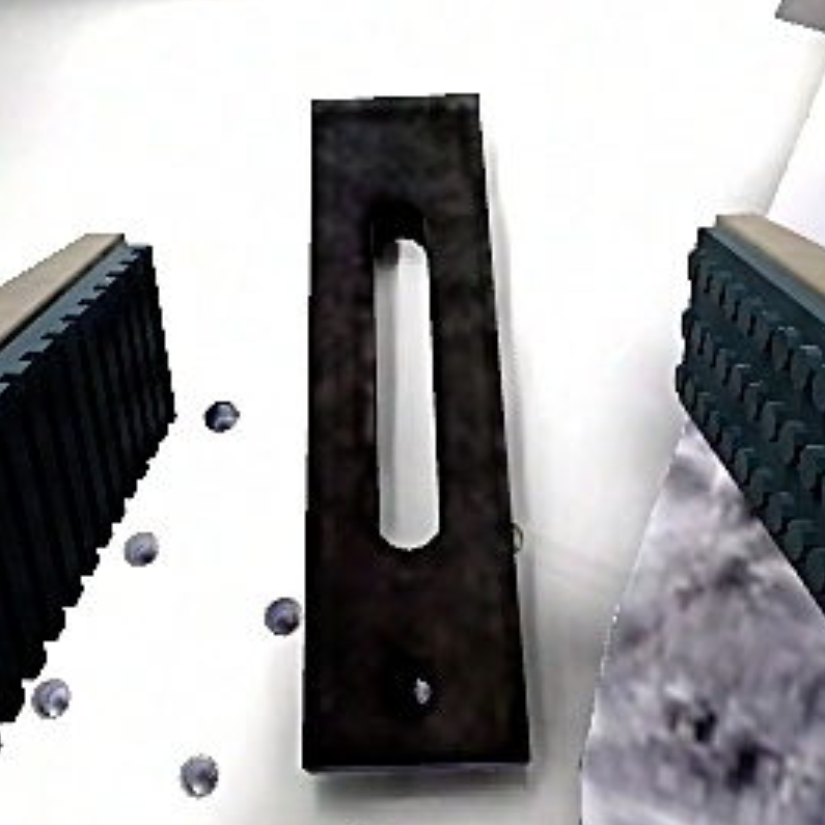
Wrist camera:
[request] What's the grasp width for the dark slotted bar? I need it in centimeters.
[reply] 3.0 cm
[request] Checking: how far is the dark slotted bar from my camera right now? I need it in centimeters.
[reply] 16.0 cm
